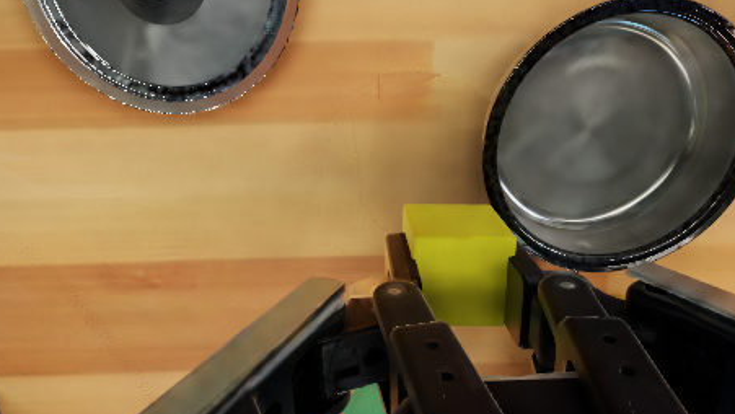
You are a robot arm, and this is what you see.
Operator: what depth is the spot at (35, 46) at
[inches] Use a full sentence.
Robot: The distance from the camera to the spot at (35, 46) is 8 in.
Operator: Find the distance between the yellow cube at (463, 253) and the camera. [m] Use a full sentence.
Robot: The distance from the camera to the yellow cube at (463, 253) is 0.14 m.
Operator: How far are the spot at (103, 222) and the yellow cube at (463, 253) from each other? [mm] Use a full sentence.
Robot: The yellow cube at (463, 253) lies at a distance from the spot at (103, 222) of about 160 mm.
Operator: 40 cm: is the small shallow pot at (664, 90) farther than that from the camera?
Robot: No.
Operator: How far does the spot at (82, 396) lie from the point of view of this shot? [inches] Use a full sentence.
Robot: Looking through the camera, the spot at (82, 396) is about 10 in away.
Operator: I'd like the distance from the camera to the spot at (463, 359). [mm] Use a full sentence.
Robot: From where the picture was taken, the spot at (463, 359) is about 89 mm away.
